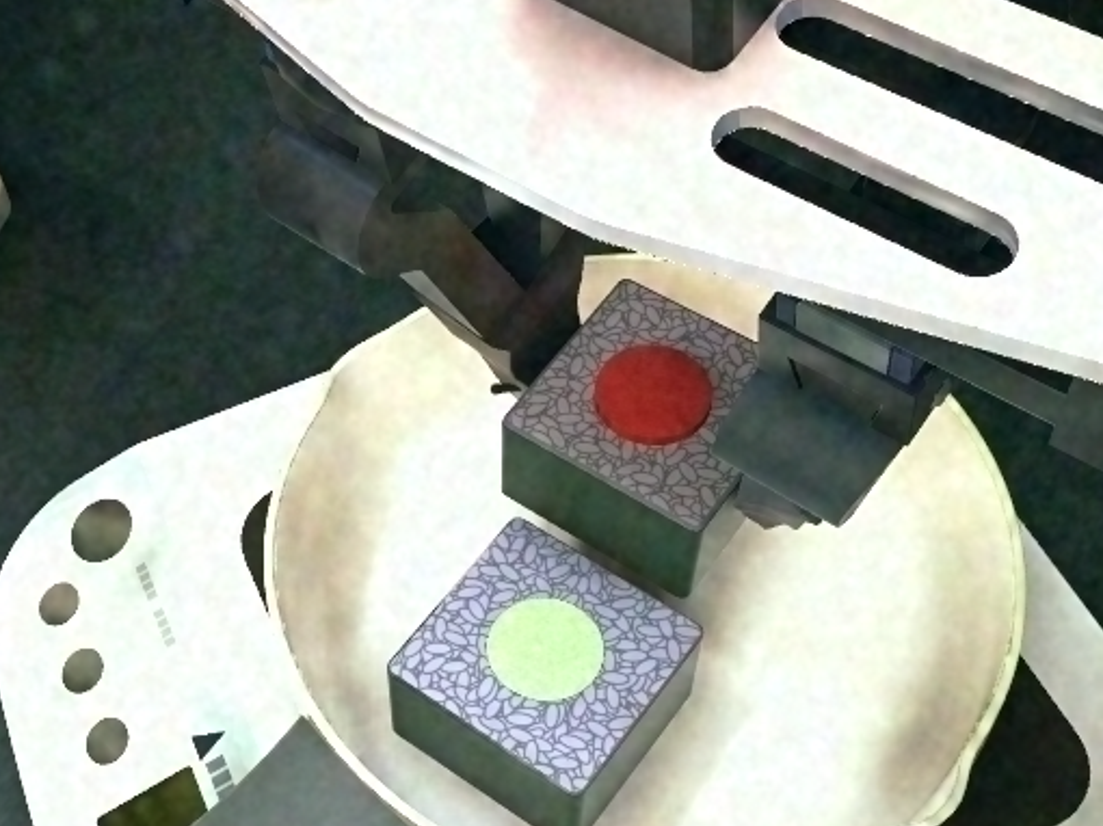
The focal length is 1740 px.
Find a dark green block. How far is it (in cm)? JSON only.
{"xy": [520, 675], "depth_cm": 27.2}
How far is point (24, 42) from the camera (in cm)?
45.7
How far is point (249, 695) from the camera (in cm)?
30.5
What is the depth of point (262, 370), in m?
0.388
